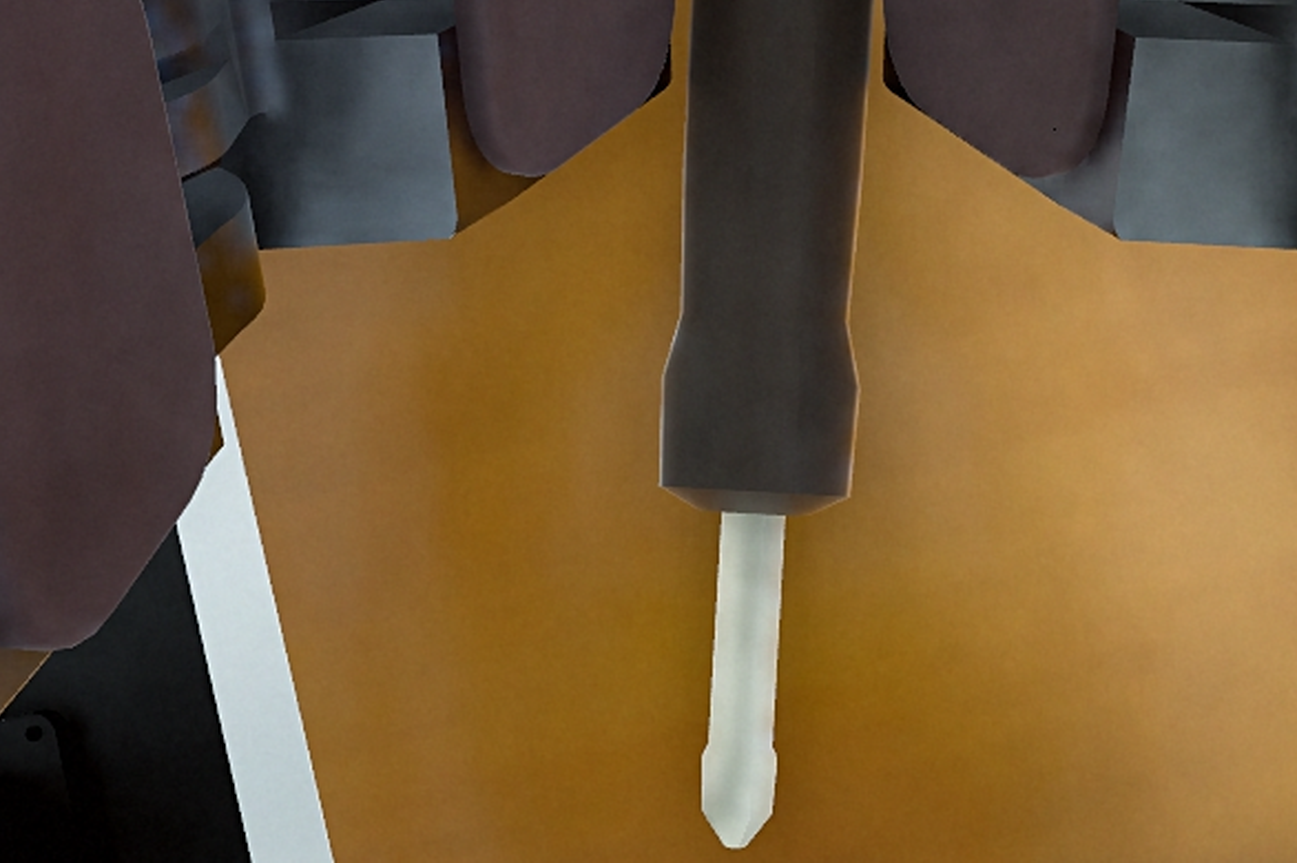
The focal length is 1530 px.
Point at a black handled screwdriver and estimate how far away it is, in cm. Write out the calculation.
Location: (760, 113)
Endpoints: (664, 370), (858, 380)
Apparent span = √((858 - 664)² + (380 - 370)²) = 194 px
Actual span ≈ 1.8 cm
Depth = focal length × actual span / apparent span = 1530 × 1.8 / 194 = 14.2 cm
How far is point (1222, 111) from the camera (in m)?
0.11
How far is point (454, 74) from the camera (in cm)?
10.6
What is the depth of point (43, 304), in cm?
6.3
